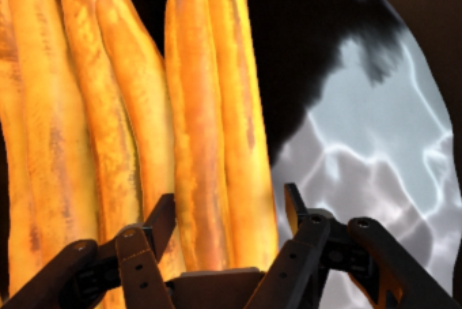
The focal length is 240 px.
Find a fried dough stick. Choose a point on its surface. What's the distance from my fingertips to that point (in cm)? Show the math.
Where the fingertips would meet: pixel (230, 196), depth ~ 16.3 cm
Fried dough stick: pixel (197, 71), depth ~ 14.3 cm
Forward = object depth - fingertip depth = 14.3 - 16.3 = -2.0 cm
Right of the fingertips ~ -1.9 cm
Down from the fingertips ~ -8.1 cm
Straight-line distance = sqrt(forward**2 + right**2 + down**2) = sqrt((-2.0)**2 + (-1.9)**2 + (-8.1)**2) = 8.6 cm
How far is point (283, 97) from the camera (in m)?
0.172
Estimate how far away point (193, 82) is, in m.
0.142
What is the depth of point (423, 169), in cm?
17.0
